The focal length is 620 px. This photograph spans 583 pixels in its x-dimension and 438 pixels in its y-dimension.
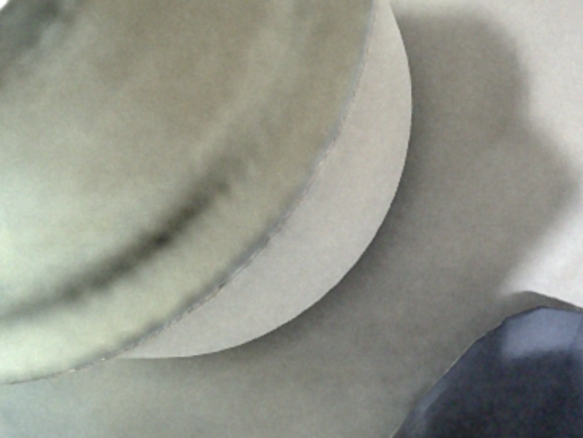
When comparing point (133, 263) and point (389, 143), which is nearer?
point (133, 263)

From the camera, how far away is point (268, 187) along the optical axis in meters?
0.129

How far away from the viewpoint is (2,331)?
0.470ft

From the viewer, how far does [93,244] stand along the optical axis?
13.4cm

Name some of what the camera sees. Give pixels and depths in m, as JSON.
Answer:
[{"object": "metal pot", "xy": [227, 318], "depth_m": 0.170}]

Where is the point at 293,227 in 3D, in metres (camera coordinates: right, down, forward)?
(0.001, 0.002, 0.150)

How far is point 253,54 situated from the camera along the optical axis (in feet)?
0.429

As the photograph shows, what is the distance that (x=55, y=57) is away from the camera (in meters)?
0.143

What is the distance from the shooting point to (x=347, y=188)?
163 millimetres

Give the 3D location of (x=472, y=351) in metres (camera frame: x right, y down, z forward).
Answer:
(0.051, 0.037, 0.168)

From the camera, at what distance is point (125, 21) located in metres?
0.140

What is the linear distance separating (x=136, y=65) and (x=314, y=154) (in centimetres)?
4.1

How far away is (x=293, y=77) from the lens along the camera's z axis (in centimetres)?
13.1

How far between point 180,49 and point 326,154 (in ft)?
0.119

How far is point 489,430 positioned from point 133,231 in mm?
107

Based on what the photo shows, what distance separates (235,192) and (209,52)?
29 millimetres
